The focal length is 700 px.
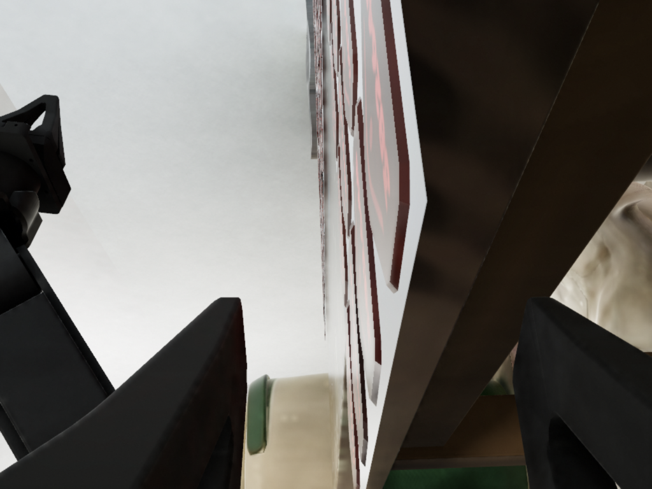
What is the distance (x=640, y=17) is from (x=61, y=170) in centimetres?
56.5

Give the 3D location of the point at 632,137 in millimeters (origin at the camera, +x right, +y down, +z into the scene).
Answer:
(93, -32, 213)

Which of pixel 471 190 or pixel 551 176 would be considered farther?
pixel 551 176

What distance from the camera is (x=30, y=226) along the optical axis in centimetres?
60.3

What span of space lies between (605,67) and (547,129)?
28 millimetres

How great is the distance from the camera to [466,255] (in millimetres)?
163

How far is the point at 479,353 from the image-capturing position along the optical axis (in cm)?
39.3

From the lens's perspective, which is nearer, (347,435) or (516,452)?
(347,435)

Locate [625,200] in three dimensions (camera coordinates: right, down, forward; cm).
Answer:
(63.3, -9.2, 147.9)

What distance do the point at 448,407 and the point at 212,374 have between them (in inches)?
17.98

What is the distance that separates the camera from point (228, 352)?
7.5cm

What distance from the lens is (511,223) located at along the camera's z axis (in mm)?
258

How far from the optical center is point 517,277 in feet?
0.99

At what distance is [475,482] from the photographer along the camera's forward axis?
0.81m

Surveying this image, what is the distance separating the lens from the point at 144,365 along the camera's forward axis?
64mm

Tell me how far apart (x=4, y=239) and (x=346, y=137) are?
1.565ft

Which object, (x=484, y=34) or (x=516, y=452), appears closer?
(x=484, y=34)

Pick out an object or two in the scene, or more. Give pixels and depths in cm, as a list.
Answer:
- red sticker sheet [371, 150]: 6.8 cm
